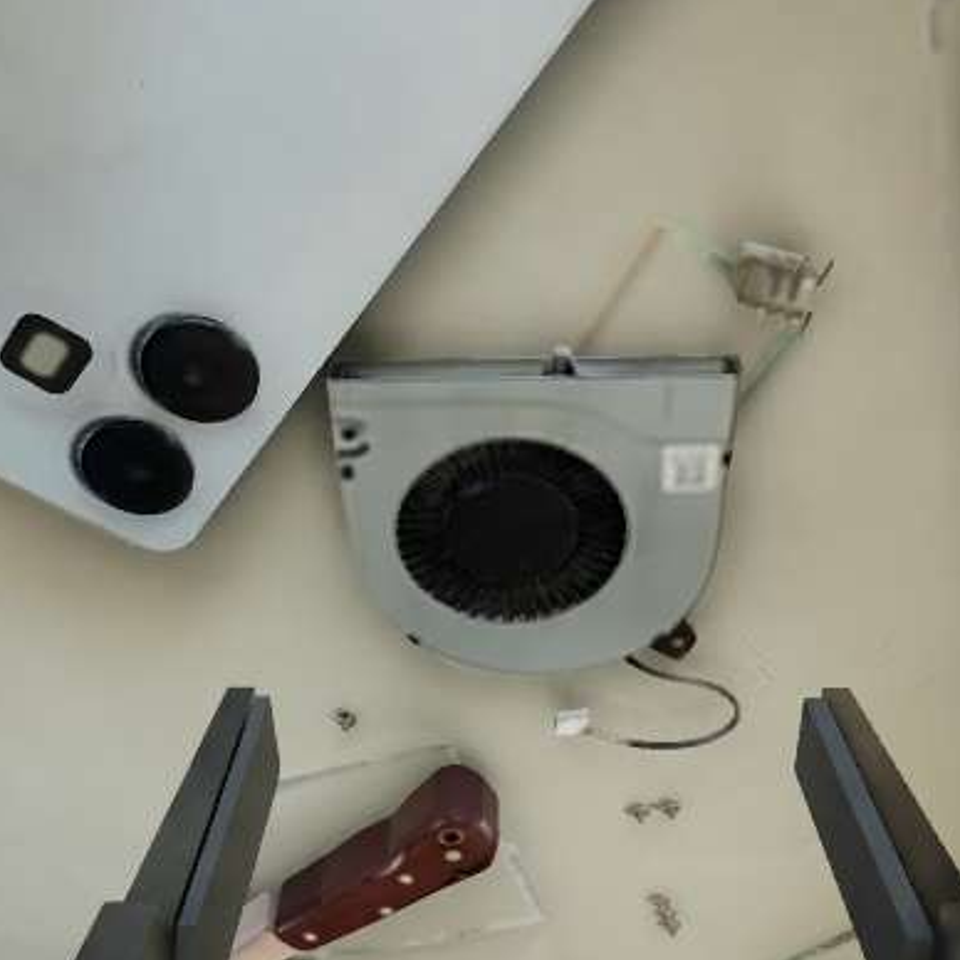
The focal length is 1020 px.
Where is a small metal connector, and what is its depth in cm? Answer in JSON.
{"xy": [775, 273], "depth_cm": 16.2}
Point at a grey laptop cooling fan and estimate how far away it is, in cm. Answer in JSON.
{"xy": [567, 520], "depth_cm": 19.0}
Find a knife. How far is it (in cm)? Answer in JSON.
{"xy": [446, 817], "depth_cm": 22.3}
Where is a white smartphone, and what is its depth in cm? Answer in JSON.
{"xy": [360, 1], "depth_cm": 14.0}
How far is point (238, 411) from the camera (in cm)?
17.2
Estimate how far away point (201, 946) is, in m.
0.116
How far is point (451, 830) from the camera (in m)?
0.224
